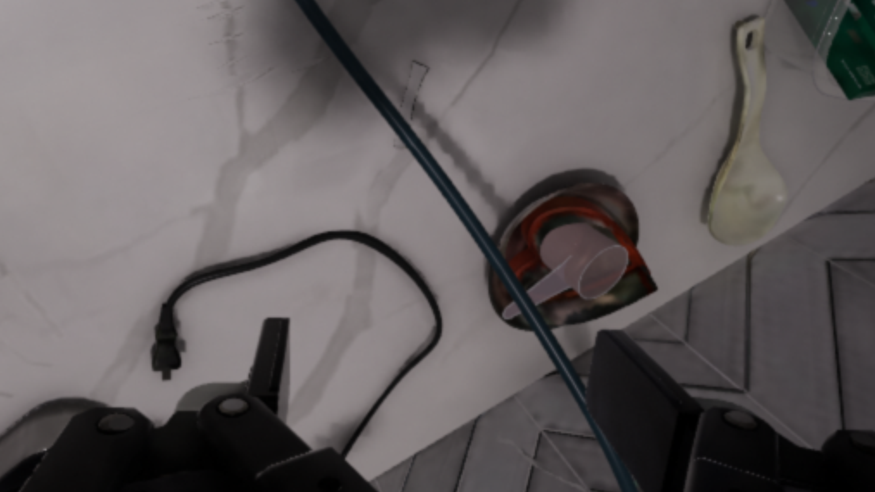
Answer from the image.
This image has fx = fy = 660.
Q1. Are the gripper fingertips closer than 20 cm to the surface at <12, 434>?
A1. no

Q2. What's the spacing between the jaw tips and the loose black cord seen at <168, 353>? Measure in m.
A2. approximately 0.315 m

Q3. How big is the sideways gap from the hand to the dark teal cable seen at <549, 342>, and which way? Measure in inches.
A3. 3.7 in to the right

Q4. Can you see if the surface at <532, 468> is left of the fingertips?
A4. no

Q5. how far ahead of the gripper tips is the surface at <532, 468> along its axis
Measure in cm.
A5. approximately 31.5 cm

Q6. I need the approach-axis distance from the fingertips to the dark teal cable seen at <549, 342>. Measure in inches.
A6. approximately 6.9 in

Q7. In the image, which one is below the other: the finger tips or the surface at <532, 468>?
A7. the surface at <532, 468>

